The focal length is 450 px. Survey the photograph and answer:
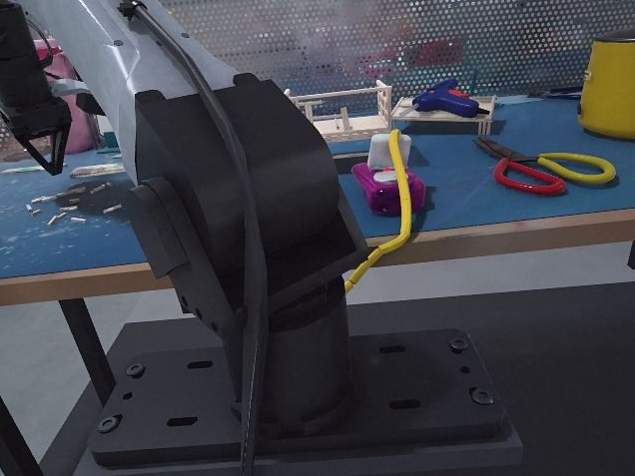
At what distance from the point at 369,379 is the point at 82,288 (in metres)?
0.306

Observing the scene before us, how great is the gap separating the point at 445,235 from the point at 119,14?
12.22 inches

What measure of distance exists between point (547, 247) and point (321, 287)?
0.302 metres

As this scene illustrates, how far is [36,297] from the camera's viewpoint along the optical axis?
1.380ft

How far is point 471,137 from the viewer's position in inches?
27.47

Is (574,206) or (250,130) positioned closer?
(250,130)

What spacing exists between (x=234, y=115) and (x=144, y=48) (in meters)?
0.059

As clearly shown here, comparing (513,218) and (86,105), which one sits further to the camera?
(86,105)

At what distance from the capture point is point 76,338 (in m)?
1.182

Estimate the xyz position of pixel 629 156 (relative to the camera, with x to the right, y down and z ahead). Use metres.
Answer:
(0.384, -0.101, 0.555)

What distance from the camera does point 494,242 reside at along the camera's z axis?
0.415m

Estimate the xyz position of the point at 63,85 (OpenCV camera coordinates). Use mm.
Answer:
(-324, -195, 577)

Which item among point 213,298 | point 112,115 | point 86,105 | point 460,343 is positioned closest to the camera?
point 213,298

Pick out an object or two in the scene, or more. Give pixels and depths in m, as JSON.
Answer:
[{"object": "yellow bent strip", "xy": [405, 232], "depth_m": 0.411}, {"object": "red yellow handled scissors", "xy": [511, 156], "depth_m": 0.567}, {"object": "blue glue gun", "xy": [459, 105], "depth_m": 0.694}]

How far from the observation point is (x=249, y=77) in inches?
8.42

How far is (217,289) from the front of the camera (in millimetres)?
174

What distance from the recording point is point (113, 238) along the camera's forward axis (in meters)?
0.479

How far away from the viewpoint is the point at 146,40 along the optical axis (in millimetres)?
212
